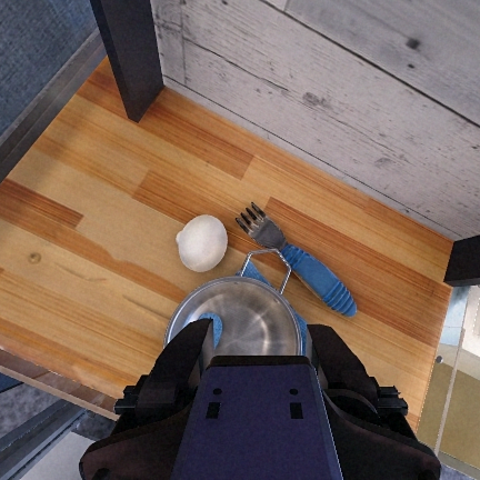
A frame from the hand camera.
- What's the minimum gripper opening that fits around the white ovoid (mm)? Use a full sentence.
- Width-wise, the white ovoid comes in at 41 millimeters.
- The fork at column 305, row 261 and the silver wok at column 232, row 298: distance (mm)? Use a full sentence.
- The real-world distance between the fork at column 305, row 261 and the silver wok at column 232, row 298 is approximately 69 millimeters.
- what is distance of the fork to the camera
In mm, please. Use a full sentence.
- Seen from the camera, the fork lies at a depth of 254 millimeters.
